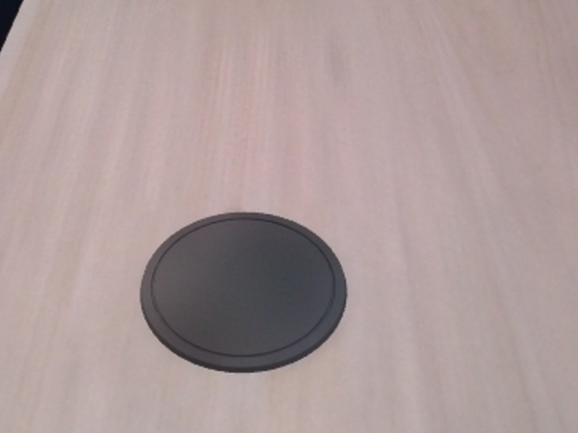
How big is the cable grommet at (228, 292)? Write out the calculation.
Real size ≈ 4.9 cm
Edges: (139, 292), (347, 292)
Size in pixels = 347 − 139 = 208 px
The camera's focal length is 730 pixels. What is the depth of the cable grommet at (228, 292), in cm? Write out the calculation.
Distance = focal length × real size ÷ size in pixels = 730 × 4.9 ÷ 208 = 17.2 cm
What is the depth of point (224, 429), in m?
0.152
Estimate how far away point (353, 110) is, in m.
0.220
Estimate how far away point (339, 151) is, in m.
0.208
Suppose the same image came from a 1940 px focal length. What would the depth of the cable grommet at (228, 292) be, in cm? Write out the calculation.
Distance = focal length × real size ÷ size in pixels = 1940 × 4.9 ÷ 208 = 45.7 cm
